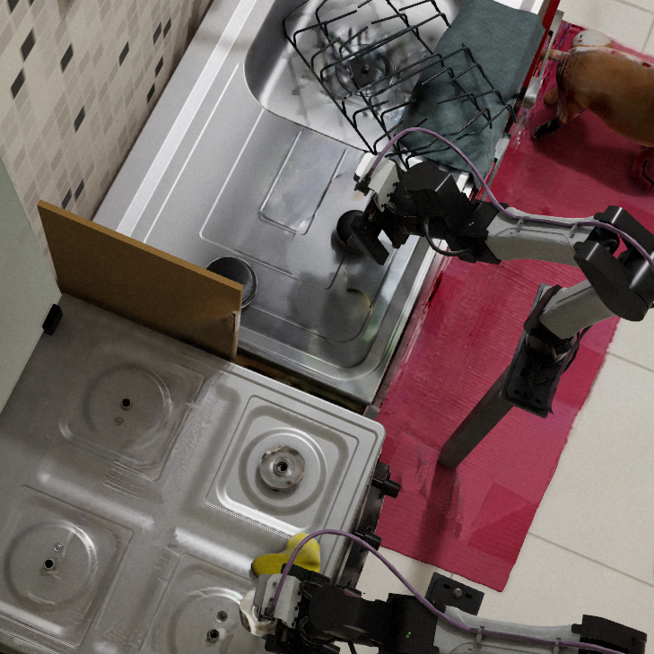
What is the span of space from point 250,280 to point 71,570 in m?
0.512

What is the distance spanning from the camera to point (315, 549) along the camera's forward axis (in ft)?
5.902

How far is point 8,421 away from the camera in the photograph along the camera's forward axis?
183.1 centimetres

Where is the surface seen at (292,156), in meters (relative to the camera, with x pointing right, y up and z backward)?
(-0.058, 0.284, -2.024)

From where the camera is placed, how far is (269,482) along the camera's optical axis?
1826 millimetres

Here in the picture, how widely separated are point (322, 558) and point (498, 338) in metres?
1.143

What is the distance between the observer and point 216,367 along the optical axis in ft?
6.193

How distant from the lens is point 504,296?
2869mm

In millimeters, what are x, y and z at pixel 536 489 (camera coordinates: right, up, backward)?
(467, -362, -2732)

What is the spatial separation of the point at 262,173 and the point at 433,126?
306 millimetres

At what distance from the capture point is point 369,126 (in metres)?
2.199

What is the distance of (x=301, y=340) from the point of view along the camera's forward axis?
192.4 centimetres

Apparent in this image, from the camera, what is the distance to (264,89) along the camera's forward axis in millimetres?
2200

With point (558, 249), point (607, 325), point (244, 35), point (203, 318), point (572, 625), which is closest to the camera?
point (572, 625)

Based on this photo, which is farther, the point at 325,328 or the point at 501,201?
the point at 501,201

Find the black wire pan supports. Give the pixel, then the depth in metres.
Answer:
(406, 21), 2.165 metres

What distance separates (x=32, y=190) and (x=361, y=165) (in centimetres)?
47.0

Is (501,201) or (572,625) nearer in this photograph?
(572,625)
